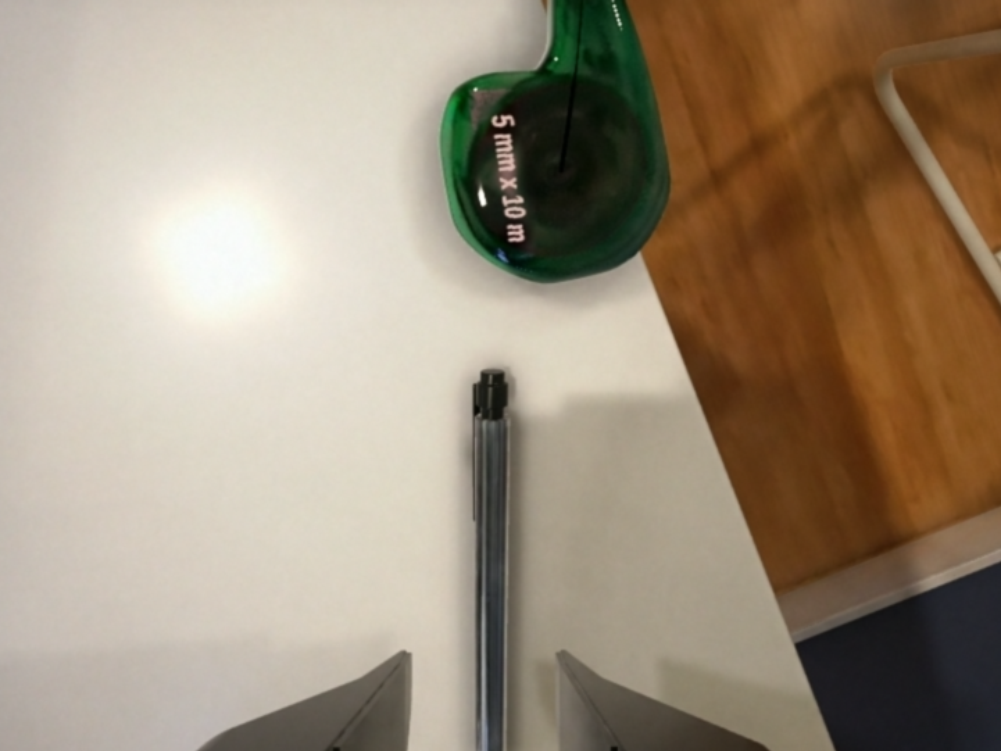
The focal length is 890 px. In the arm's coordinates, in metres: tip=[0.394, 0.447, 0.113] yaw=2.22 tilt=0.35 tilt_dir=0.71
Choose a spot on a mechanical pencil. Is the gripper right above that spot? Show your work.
Mechanical pencil: pixel (493, 386)
Where the gripper would land: (482, 585)
Offset right in the image ~ 0.003 m
Offset up in the image ~ 0.055 m
Image right, in the arm's axes = (cos(yaw), sin(yaw)) = (cos(2.22), sin(2.22)) = (-0.605, 0.797)
Image up, in the arm's axes = (-sin(yaw), cos(yaw)) = (-0.797, -0.605)
Move = offset right * image right + offset up * image up = 0.003 * (-0.605, 0.797) + 0.055 * (-0.797, -0.605) = (-0.046, -0.031) m
New position = tip + move = (0.394, 0.447) + (-0.046, -0.031) = (0.348, 0.416) m
Distance to move = sqrt((-0.046)**2 + (-0.031)**2) = 0.055 m
Lined up (within 0.02 m)? 0.055 >= 0.02, so no
